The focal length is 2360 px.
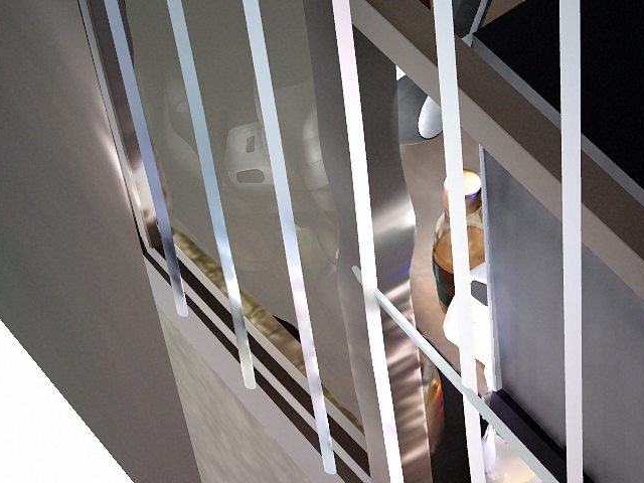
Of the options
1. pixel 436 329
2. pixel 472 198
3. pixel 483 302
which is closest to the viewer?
pixel 483 302

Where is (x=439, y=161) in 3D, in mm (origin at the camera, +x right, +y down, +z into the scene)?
(144, -98, 2899)

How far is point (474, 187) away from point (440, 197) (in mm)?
292

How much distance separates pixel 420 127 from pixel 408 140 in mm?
25

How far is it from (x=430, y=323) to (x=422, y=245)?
0.377ft

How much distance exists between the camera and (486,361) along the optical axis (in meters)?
2.432

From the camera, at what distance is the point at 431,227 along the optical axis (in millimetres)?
2839

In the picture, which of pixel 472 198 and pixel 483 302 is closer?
pixel 483 302

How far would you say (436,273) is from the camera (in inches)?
105.76

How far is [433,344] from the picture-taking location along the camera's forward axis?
273.8 cm

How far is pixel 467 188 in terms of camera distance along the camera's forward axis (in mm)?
2574

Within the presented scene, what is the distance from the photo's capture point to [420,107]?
245.7 cm

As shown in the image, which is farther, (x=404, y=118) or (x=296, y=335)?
(x=296, y=335)

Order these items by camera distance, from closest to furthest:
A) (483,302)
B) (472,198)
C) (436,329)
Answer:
1. (483,302)
2. (472,198)
3. (436,329)

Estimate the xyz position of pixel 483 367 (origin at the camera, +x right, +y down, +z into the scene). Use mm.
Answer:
(186, 145, 2713)

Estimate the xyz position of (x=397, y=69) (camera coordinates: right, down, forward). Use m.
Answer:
(0.079, -0.179, 2.466)

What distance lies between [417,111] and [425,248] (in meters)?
0.392

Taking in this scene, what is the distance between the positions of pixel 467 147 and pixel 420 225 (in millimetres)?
132

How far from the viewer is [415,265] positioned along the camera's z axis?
9.214ft

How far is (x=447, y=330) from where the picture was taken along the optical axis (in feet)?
8.049

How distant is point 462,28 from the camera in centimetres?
245.5

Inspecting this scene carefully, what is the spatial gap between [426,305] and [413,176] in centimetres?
19.4

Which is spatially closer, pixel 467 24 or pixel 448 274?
pixel 467 24
